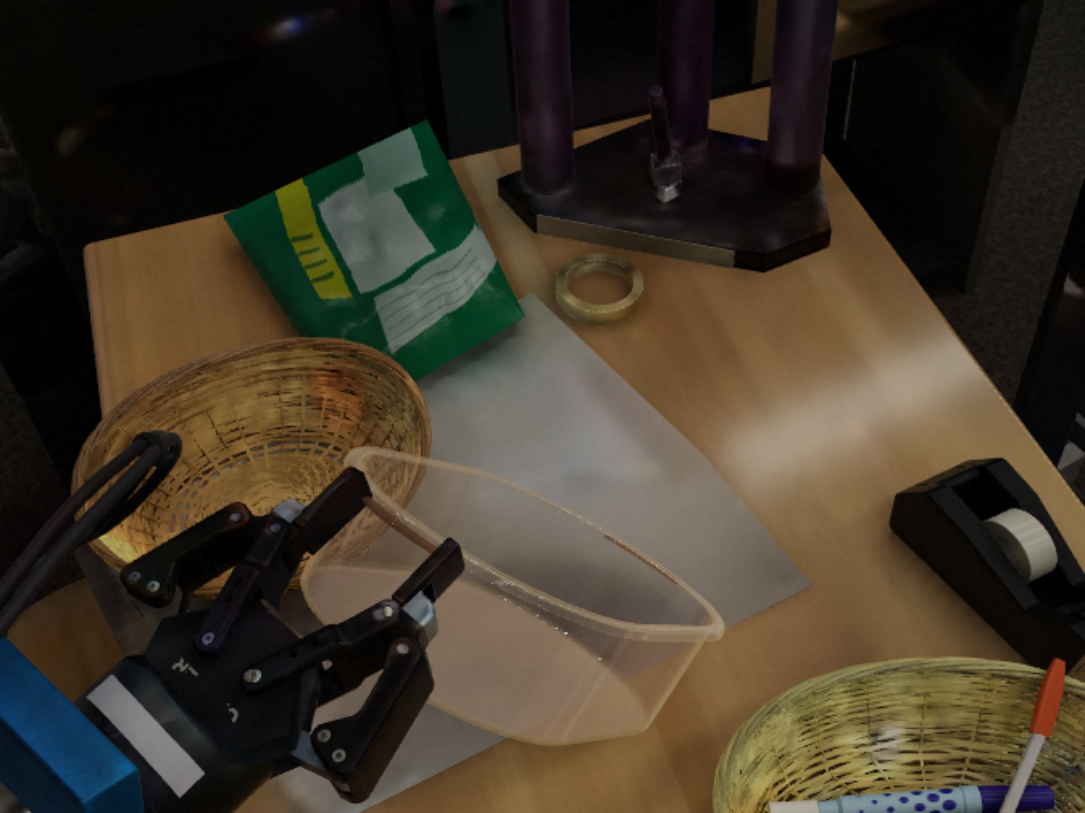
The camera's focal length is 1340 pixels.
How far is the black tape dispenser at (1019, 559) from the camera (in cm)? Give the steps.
Physical size ≈ 6.9 cm
Endpoints: (972, 608), (1055, 524)
Size in the image = sqrt((1055 - 972)^2 + (608 - 524)^2) = 118 px
Depth = focal length * physical size / size in the image = 1340 * 6.9 / 118 = 78.4 cm
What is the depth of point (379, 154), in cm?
108.1
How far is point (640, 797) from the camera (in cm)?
73.5
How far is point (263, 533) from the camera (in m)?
0.56
